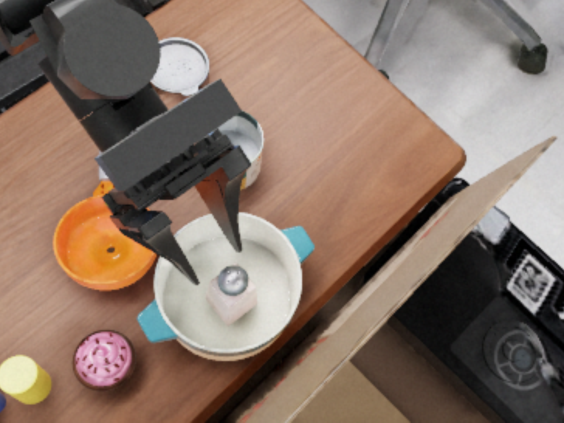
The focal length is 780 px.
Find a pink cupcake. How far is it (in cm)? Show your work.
Location: (98, 352)
Edges: (72, 361), (136, 361)
Apparent size = 136 − 72 = 64 px
Physical size ≈ 5.0 cm
Depth = focal length × physical size / apparent size = 780 × 5.0 / 64 = 60.9 cm
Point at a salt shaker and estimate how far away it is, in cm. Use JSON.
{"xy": [230, 306], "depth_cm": 66.0}
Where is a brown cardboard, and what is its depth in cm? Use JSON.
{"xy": [335, 389], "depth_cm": 82.9}
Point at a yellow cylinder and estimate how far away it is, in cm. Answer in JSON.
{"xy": [13, 380], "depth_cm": 60.7}
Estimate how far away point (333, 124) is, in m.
0.817
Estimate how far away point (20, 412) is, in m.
0.653
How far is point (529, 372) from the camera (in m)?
0.825
